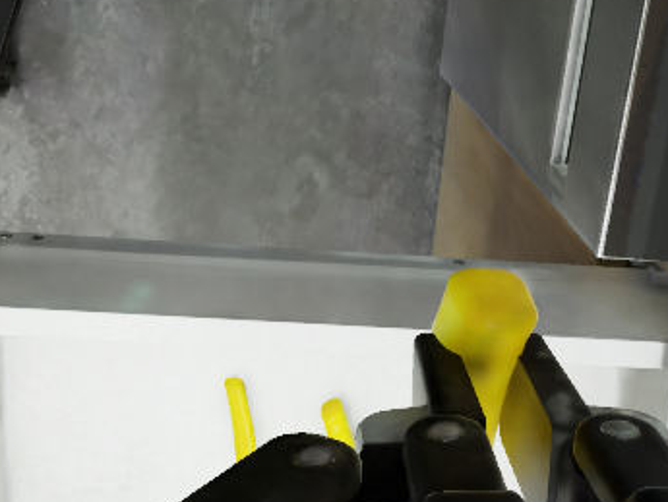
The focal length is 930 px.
[INFO] the surface at x=304, y=130 distance from lens: 119.1 cm
[INFO] depth of the yellow toy fry at pixel x=485, y=340: 15.3 cm
[INFO] greater camera distance (the surface at x=177, y=146, the surface at x=401, y=289): the surface at x=177, y=146
